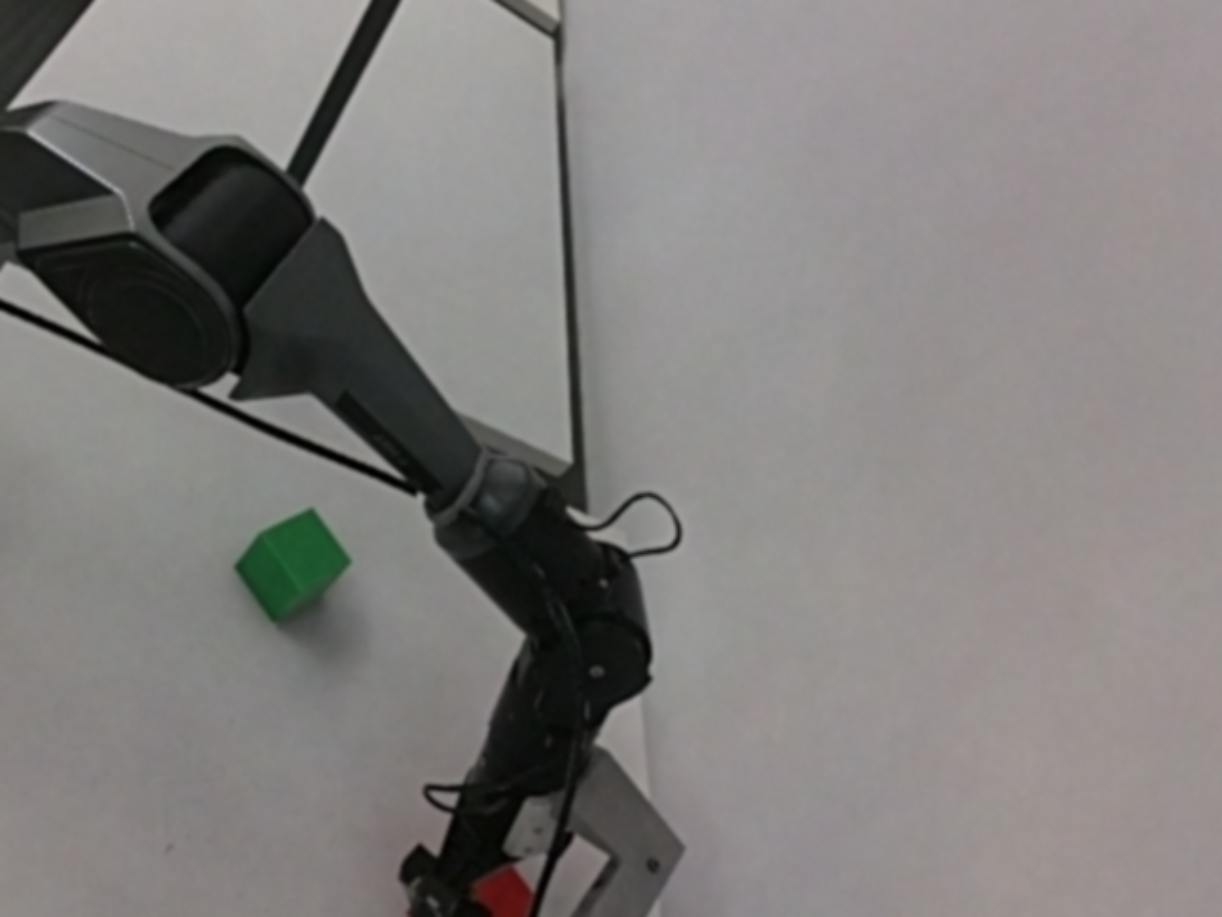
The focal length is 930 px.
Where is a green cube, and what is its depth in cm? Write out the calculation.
Position in the image: (287, 551)
Edges: (250, 591), (331, 535)
Size in pixels = sqrt((331 - 250)**2 + (591 - 535)**2) = 98 px
Actual size ~ 6.9 cm
Distance from the camera = focal length * actual size / size in pixels = 930 * 6.9 / 98 = 65.5 cm
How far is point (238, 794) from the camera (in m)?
0.571
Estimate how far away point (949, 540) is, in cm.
59.6
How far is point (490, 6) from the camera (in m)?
1.575
